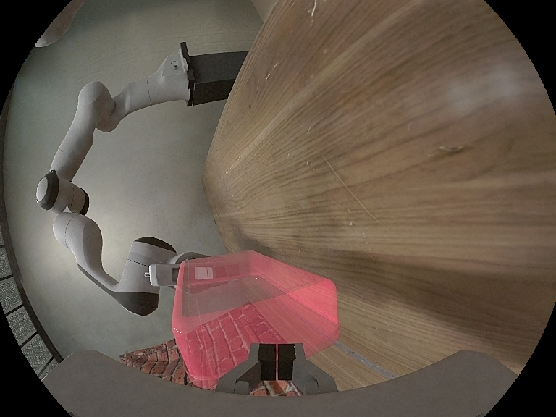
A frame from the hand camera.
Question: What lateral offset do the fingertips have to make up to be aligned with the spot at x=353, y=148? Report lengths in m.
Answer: 0.06 m to the right.

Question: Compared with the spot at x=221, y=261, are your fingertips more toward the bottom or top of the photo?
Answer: Bottom.

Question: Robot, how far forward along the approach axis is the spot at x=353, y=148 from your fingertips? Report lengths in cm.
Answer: 4 cm.

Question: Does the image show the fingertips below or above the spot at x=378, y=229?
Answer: Below.

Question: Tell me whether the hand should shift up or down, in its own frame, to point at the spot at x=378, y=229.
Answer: Up.

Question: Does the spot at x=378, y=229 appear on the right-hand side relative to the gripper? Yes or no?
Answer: Yes.

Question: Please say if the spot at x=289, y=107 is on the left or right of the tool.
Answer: Right.

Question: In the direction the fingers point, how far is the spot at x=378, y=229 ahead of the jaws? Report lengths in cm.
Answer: 5 cm.

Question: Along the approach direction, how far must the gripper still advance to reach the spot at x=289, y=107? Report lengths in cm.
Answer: 9 cm.

